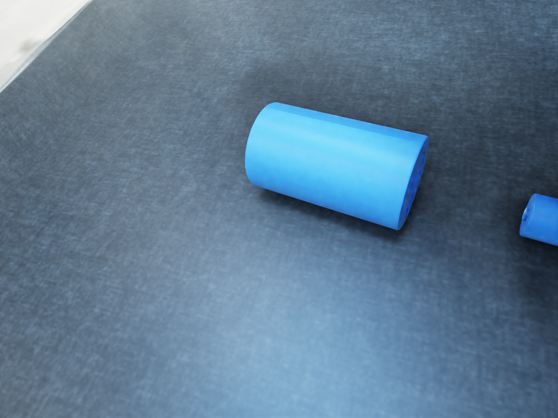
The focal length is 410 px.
[request] camera distance: point x=393, y=257 less than point x=151, y=115?
[reply] Yep.
[request] What's the depth of the large blue cylinder seen at x=326, y=159 in this frame?
[reply] Depth: 0.136 m.
[request] Which is farther away in this picture, point x=212, y=388 or point x=173, y=257?
[reply] Point x=173, y=257 is farther.
[request] Estimate the distance from the camera to point x=51, y=57.
[reply] I'd say 0.257 m.
[request] Given point x=178, y=148 and point x=130, y=337, return the one farther from the camera.
[reply] Point x=178, y=148 is the more distant one.
